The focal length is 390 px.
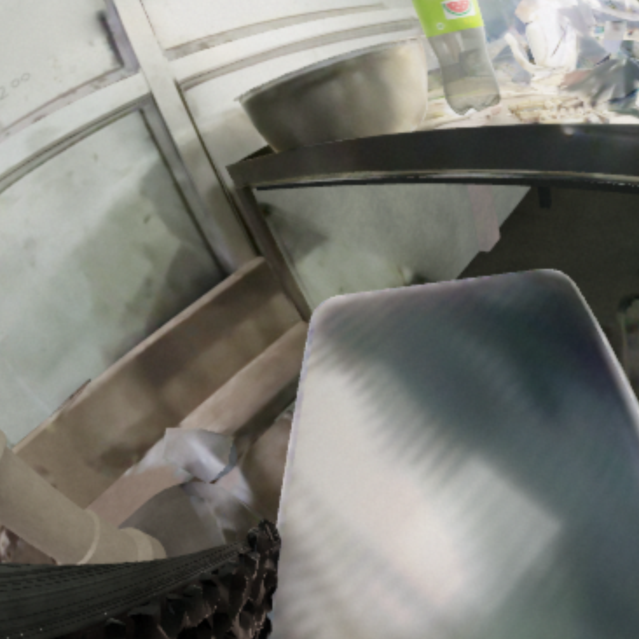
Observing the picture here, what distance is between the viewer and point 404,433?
0.069 metres

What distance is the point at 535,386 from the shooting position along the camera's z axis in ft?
0.219

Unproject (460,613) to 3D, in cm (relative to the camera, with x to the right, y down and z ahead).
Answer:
(1.9, 4.3, 4.2)

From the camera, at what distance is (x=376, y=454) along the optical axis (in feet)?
0.220

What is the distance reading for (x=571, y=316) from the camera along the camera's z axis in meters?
0.076

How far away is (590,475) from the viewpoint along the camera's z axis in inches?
1.97

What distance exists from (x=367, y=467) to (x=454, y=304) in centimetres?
4.6

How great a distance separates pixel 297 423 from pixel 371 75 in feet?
1.214

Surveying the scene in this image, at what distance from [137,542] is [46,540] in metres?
0.113

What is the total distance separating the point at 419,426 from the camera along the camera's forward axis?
69mm

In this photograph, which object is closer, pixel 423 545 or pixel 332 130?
pixel 423 545

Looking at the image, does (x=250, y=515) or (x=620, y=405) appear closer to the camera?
(x=620, y=405)

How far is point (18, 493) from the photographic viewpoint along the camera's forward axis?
231 millimetres

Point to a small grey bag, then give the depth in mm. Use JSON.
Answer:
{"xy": [205, 456], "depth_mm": 425}

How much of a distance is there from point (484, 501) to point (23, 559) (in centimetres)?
61.6

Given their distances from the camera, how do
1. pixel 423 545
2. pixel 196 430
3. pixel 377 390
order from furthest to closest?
1. pixel 196 430
2. pixel 377 390
3. pixel 423 545

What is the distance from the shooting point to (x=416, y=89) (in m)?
0.368

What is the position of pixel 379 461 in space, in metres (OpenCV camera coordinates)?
(0.010, 0.026, 0.066)
